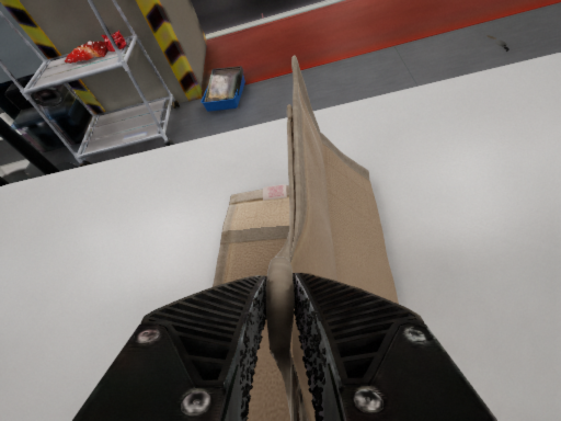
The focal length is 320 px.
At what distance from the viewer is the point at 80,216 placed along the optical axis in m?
0.43

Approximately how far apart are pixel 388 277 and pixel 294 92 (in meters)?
0.17

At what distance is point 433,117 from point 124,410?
1.403 feet

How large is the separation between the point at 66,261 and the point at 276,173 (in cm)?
27.2

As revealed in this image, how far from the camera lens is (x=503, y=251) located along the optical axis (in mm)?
282

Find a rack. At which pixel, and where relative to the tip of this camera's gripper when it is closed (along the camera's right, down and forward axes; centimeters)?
[135, 132], offset (-83.4, -48.1, 173.8)

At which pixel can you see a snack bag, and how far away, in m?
[92,46], 1.602 m

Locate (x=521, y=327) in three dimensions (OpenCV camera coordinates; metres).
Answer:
(0.182, 0.088, 0.246)

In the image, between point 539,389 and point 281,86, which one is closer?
point 539,389

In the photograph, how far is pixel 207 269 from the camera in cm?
33.8

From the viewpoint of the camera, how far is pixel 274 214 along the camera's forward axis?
356 millimetres

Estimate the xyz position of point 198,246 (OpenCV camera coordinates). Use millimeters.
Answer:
(-90, 39, 358)

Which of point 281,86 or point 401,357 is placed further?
point 281,86

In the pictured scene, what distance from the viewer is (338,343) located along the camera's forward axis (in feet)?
0.24

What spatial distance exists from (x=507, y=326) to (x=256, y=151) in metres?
0.32

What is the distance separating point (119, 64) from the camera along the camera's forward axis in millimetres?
1508

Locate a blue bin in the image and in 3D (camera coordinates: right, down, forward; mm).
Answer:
[216, 97], at (-374, -661, 1894)

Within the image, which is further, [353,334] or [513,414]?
[513,414]

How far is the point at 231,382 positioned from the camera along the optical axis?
0.210 feet

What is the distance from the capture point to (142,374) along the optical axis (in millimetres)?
64
